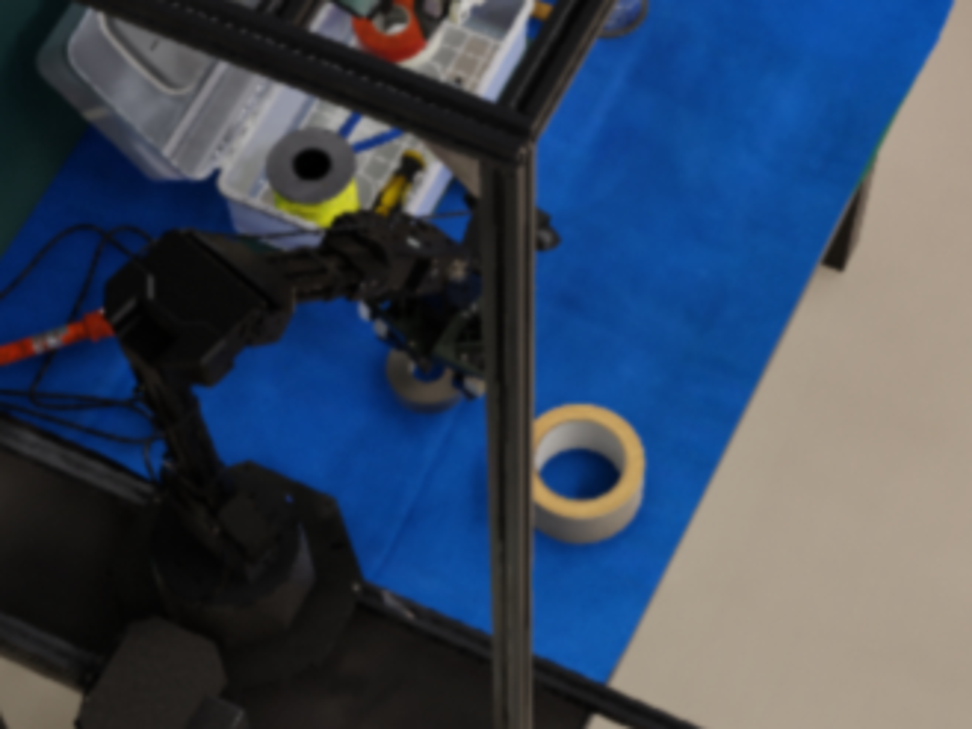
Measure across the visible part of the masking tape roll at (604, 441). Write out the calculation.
True size ≈ 11.9 cm
Opposite edges: (586, 542), (590, 405)
Apparent size = √((590 − 586)² + (542 − 405)²) = 137 px
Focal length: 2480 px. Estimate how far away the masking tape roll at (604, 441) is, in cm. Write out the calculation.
Distance from the camera = focal length × true size / apparent size = 2480 × 11.9 / 137 = 215.4 cm
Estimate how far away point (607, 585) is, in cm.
210.9
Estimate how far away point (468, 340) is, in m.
2.06
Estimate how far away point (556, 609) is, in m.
2.10
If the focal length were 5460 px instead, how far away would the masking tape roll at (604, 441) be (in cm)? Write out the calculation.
Distance from the camera = focal length × true size / apparent size = 5460 × 11.9 / 137 = 474.3 cm
